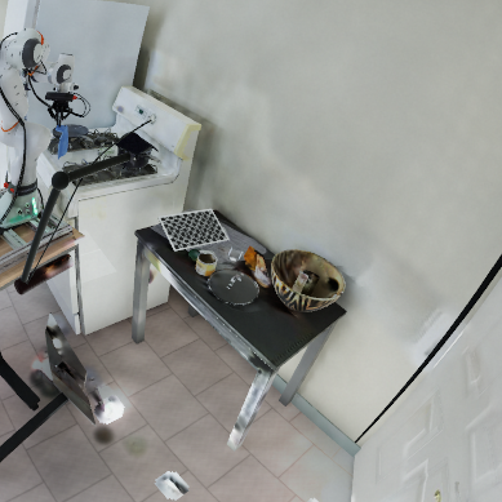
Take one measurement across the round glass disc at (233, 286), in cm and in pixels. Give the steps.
Actual size ≈ 21.0 cm
Opposite edges: (210, 275), (256, 298)
Size in pixels = √((256 - 210)² + (298 - 275)²) = 51 px
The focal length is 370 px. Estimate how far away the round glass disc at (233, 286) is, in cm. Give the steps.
Depth = focal length · actual size / size in pixels = 370 · 21.0 / 51 = 152.4 cm
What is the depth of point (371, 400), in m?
1.66
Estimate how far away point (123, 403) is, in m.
1.65
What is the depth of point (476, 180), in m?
1.11
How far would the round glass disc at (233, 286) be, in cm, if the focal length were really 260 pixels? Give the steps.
Depth = focal length · actual size / size in pixels = 260 · 21.0 / 51 = 107.1 cm
